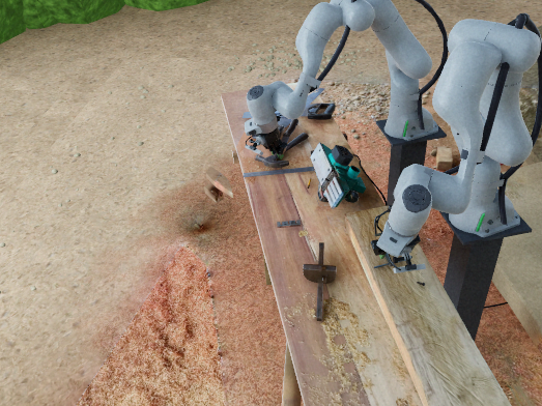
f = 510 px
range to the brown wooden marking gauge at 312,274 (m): 1.57
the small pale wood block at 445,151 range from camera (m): 3.20
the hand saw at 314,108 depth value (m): 2.40
